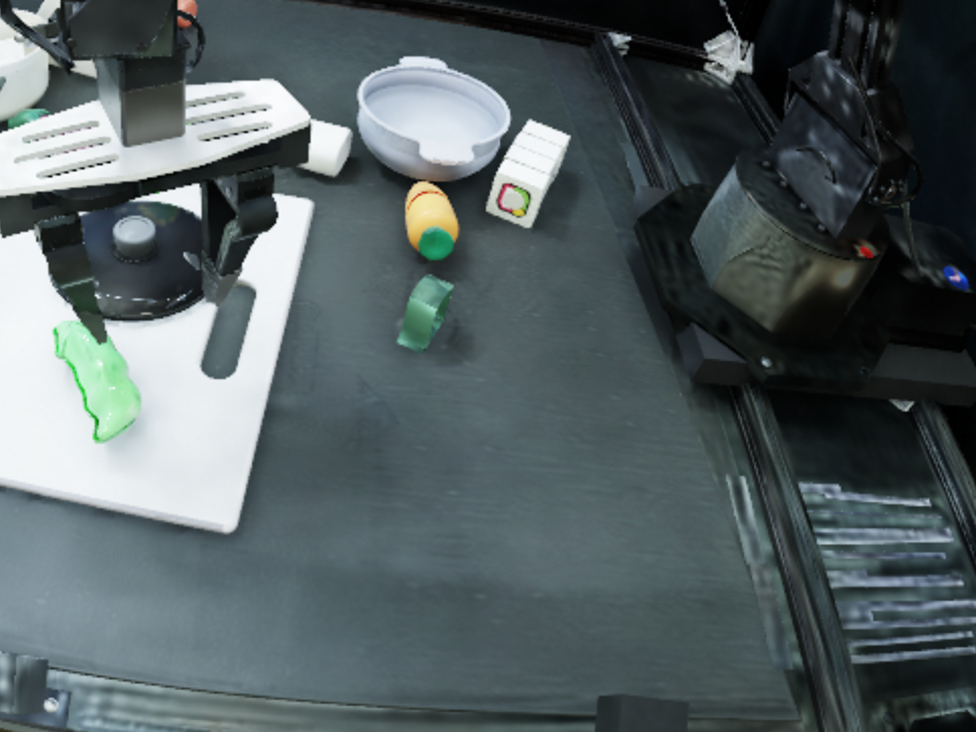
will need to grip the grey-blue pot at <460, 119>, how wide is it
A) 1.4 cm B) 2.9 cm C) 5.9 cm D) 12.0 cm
D
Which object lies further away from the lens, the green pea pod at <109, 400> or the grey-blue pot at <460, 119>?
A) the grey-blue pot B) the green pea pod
A
